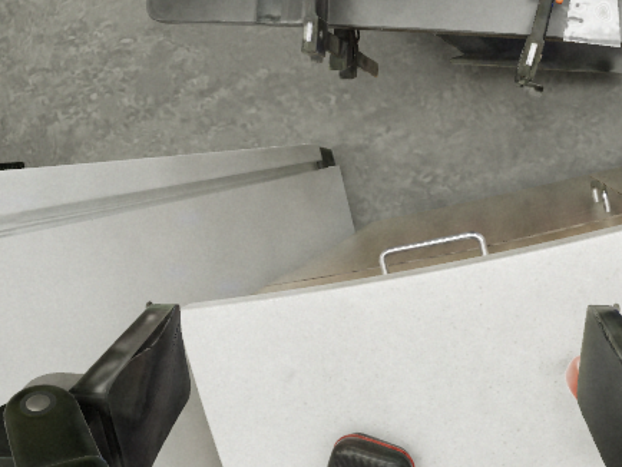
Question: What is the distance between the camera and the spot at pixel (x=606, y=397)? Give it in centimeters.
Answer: That's 10.1 centimeters.

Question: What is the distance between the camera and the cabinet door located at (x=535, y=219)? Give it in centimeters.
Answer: That's 73.1 centimeters.

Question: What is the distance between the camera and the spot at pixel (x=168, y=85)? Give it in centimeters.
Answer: That's 151.2 centimeters.

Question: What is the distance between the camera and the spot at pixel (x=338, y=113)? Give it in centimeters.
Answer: That's 137.6 centimeters.

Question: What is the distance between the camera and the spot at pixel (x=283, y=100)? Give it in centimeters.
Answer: That's 141.5 centimeters.

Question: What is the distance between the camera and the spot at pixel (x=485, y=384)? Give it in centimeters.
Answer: That's 48.1 centimeters.

